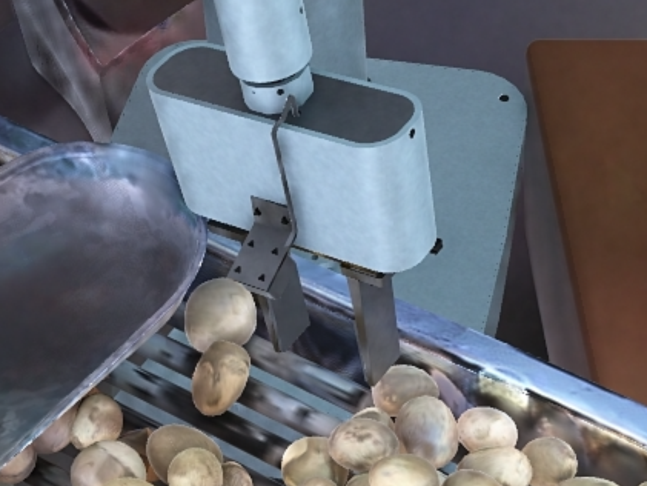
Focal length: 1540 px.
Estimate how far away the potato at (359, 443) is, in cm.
99.5
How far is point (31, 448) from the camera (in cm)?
97.8
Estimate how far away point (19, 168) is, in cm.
102.6
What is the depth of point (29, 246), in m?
1.044
